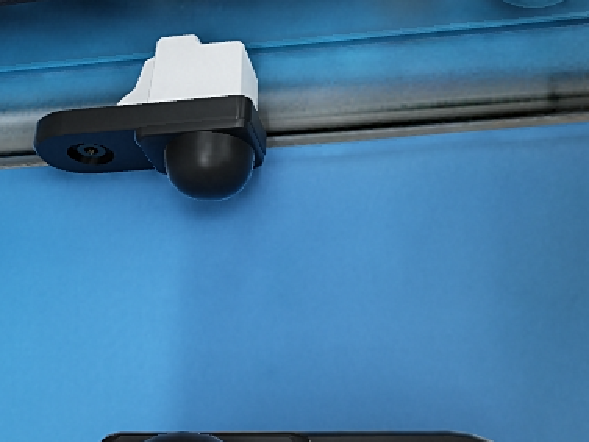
Input: Compute the depth of the spot at pixel <57, 177> in camera coordinates. A rough figure will do. Answer in a sentence.
Output: Measured from the camera, the spot at pixel <57, 177> is 22 cm away.
Input: Compute the depth of the spot at pixel <282, 53> in camera coordinates. A rough figure will do. Answer in a sentence.
Output: Measured from the camera, the spot at pixel <282, 53> is 22 cm away.
Input: Compute the depth of the spot at pixel <463, 192> in camera coordinates. A rough figure will do. Answer in a sentence.
Output: Measured from the camera, the spot at pixel <463, 192> is 20 cm away.
Input: Compute the depth of the spot at pixel <560, 114> in camera coordinates. A rough figure will do. Answer in a sentence.
Output: Measured from the camera, the spot at pixel <560, 114> is 21 cm away.
Input: Compute the depth of the spot at pixel <225, 267> in camera coordinates. A rough figure will do. Answer in a sentence.
Output: Measured from the camera, the spot at pixel <225, 267> is 21 cm away.
Input: Compute the depth of the spot at pixel <469, 242> in camera coordinates. A rough figure will do. Answer in a sentence.
Output: Measured from the camera, the spot at pixel <469, 242> is 20 cm away.
